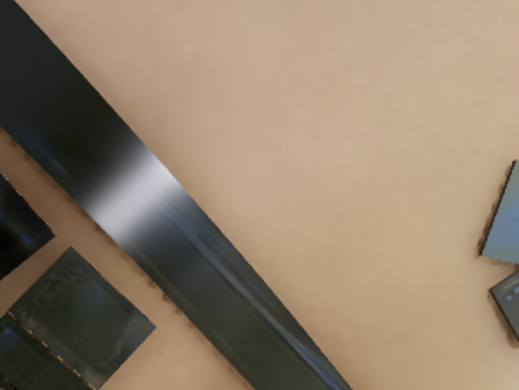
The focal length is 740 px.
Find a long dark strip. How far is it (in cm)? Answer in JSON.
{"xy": [133, 179], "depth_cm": 18.0}
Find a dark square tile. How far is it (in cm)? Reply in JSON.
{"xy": [74, 298], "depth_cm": 17.8}
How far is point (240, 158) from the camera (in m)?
0.188
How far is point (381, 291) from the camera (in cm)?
19.8
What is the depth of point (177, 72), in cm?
18.3
